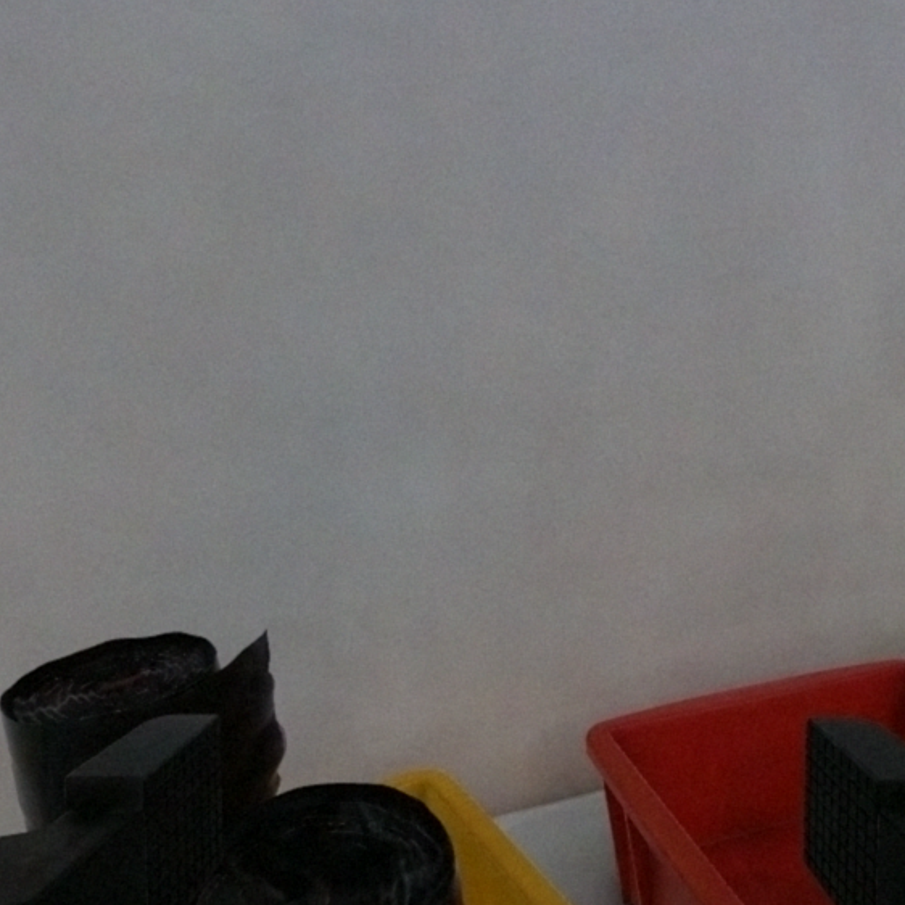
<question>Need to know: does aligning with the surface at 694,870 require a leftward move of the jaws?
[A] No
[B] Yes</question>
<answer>A</answer>
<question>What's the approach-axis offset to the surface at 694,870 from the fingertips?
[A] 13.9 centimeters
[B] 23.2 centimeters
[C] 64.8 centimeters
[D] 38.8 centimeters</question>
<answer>A</answer>
